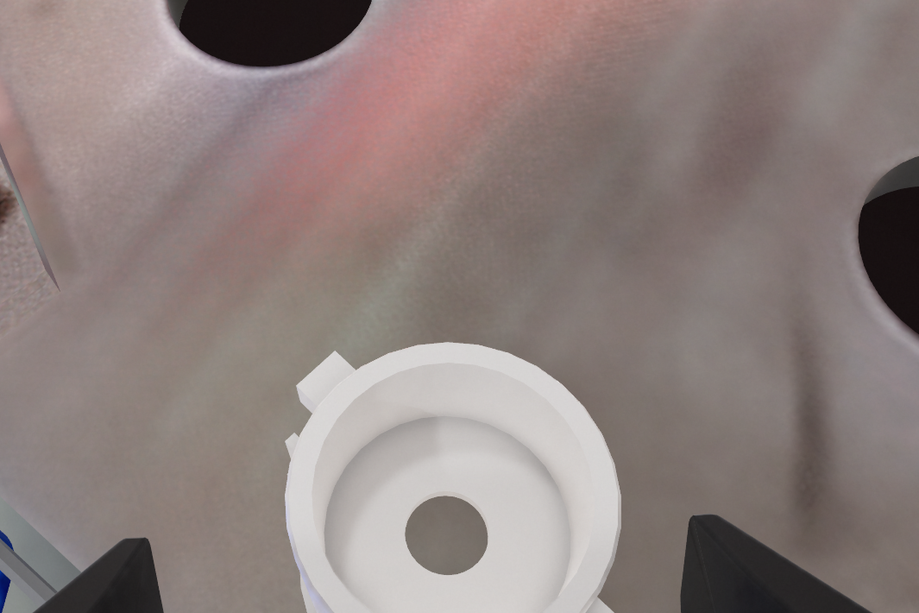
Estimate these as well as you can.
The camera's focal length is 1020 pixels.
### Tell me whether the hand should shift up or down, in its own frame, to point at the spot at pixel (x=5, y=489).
Down.

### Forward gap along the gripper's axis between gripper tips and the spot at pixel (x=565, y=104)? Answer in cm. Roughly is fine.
9 cm.

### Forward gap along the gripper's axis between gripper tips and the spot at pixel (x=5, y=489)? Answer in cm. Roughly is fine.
3 cm.

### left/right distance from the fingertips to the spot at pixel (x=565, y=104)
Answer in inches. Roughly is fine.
Right: 1 in.

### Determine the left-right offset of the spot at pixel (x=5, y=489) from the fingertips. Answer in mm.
Left: 60 mm.

